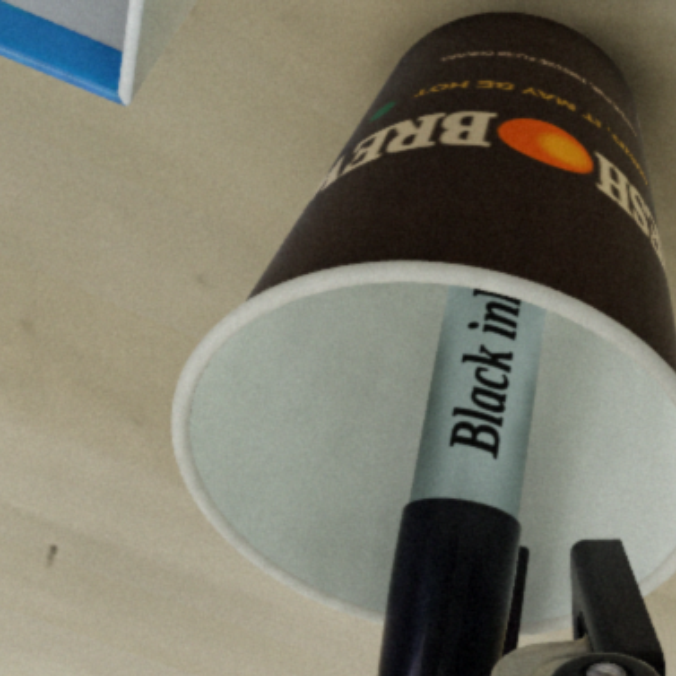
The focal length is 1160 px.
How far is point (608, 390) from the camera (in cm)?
24.0
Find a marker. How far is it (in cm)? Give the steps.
Pixel: (497, 372)
Endpoints: (428, 392), (532, 409)
Apparent span = √((532 - 428)² + (409 - 392)²) = 105 px
Real span ≈ 2.0 cm
Distance from the camera = focal length · real span / apparent span = 1160 · 2.0 / 105 = 22.1 cm
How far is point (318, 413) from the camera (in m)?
0.233
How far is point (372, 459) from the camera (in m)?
0.238
